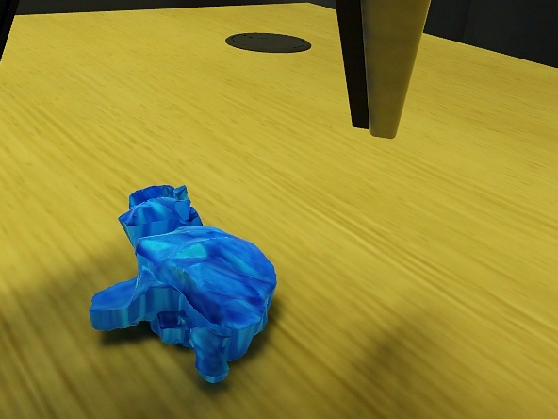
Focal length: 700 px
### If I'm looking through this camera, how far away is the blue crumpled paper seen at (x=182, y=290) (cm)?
Around 15.7cm.

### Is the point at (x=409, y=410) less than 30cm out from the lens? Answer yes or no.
yes

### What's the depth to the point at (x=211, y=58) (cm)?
About 43.3cm from the camera.

